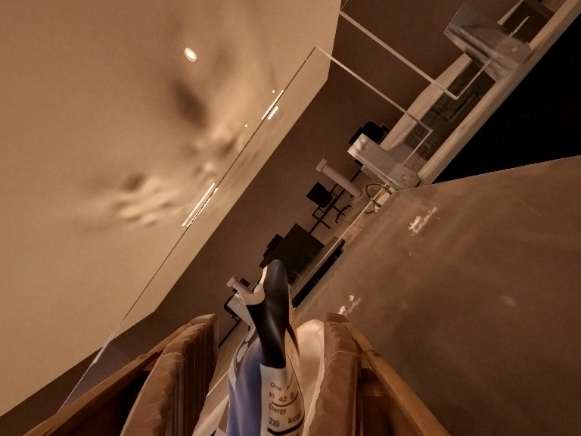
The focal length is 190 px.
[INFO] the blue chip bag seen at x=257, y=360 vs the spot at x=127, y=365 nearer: spot at x=127, y=365
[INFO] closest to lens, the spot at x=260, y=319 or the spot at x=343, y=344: spot at x=343, y=344
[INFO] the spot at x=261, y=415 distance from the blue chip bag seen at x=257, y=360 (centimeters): 3
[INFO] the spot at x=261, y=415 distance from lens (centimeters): 11
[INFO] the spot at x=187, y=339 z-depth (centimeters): 8
